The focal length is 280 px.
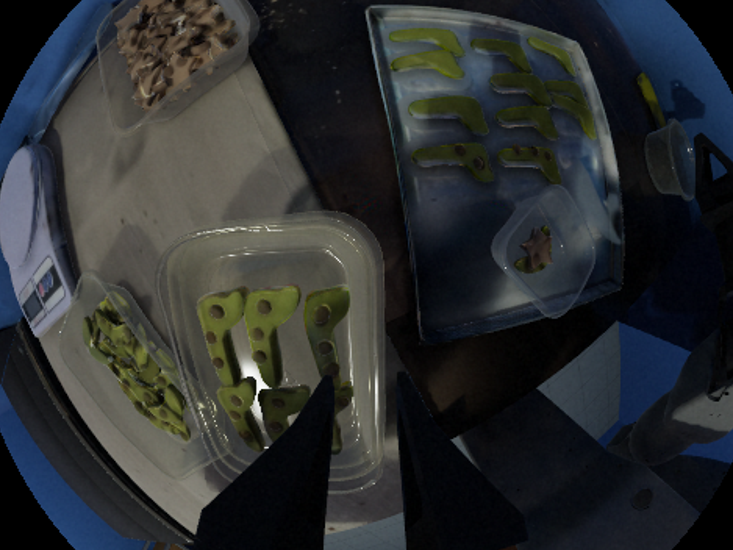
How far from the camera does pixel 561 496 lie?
226 millimetres

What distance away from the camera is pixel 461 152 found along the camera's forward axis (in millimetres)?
198

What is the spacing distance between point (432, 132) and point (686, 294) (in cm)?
68.9

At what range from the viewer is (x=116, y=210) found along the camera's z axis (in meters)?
0.175

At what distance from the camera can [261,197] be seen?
7.38 inches

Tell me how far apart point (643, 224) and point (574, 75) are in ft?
0.700

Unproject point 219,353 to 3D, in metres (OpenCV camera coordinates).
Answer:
(-0.097, 0.052, 0.161)

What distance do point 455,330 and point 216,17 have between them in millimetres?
343

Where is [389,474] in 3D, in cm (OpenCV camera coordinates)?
(2.3, 20.8, 23.8)

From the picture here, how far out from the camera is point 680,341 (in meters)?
0.358

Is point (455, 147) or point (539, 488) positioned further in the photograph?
point (539, 488)

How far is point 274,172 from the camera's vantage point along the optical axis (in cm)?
18.5

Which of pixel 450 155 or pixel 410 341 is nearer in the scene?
pixel 450 155

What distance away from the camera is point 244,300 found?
154 mm

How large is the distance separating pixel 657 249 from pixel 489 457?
1.430 feet

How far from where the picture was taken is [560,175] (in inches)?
8.47

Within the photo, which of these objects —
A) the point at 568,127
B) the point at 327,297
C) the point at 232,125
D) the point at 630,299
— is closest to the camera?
the point at 327,297

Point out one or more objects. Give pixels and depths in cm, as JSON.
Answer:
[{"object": "silver metal tray", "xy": [457, 236], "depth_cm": 21.7}, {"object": "clear box", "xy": [235, 249], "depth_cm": 15.4}, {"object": "small clear tub", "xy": [571, 235], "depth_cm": 20.4}, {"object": "white kitchen scale", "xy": [60, 275], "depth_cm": 15.9}, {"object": "green cookie", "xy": [318, 332], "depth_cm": 15.7}]
